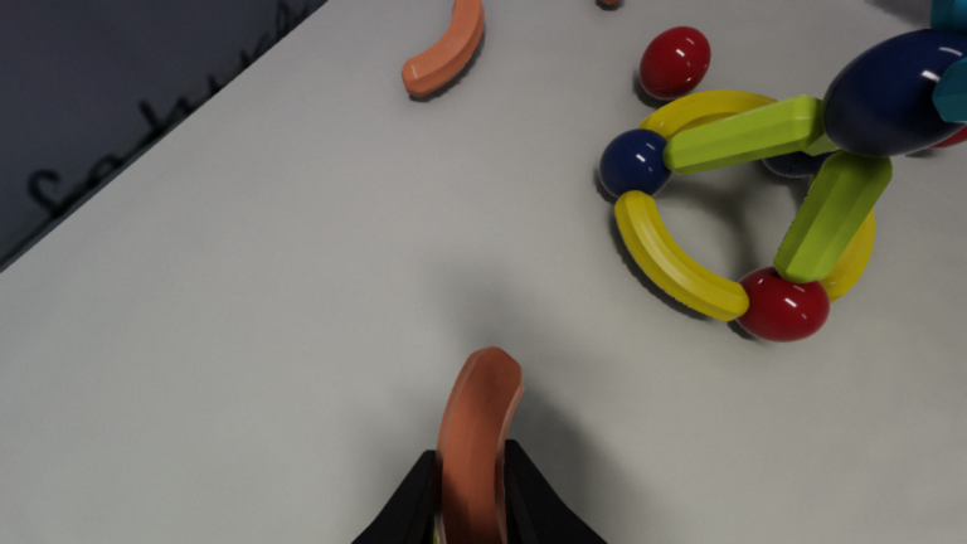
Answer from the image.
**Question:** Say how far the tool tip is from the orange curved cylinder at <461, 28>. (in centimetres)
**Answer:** Around 21.5 centimeters to the orange curved cylinder at <461, 28>.

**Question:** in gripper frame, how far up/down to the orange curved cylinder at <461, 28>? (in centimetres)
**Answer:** For the arm to point straight at the orange curved cylinder at <461, 28>, its up/down shift in the end effector's frame is 15.5 centimeters up.

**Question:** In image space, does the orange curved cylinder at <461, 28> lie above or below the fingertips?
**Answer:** The orange curved cylinder at <461, 28> appears above the fingertips in the picture.

